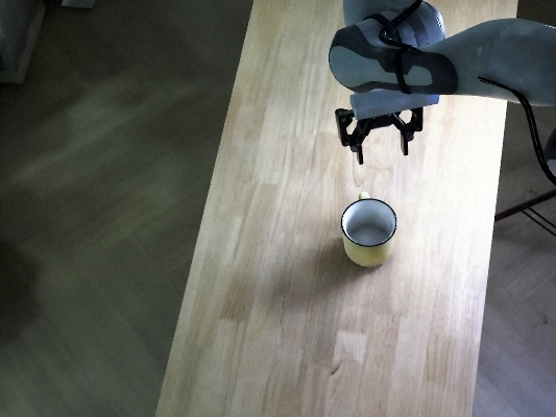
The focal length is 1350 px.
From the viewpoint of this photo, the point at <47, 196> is 3.3 m away.
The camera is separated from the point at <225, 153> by 2.5 m.
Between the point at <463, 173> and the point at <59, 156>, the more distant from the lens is the point at <59, 156>.
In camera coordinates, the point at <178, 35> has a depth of 3.5 m.
